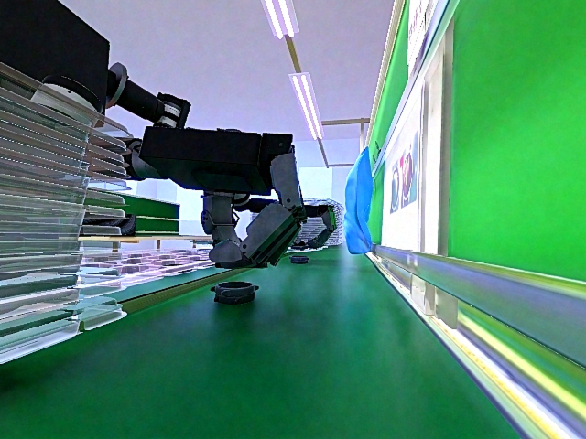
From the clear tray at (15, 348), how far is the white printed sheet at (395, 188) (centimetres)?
48 cm
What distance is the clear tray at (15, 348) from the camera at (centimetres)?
12 cm
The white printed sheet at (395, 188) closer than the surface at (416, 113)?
No
